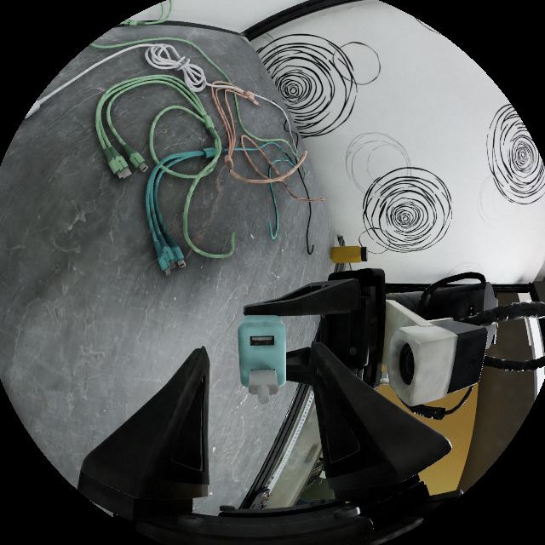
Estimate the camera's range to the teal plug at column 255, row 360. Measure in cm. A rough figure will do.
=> 10 cm
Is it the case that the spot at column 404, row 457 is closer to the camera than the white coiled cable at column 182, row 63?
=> Yes
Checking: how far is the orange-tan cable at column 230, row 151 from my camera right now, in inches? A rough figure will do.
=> 9 in
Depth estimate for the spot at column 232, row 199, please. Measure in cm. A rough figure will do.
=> 25 cm
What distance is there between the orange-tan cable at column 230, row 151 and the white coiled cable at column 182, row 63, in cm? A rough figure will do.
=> 15 cm
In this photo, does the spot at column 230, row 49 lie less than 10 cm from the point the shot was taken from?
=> No
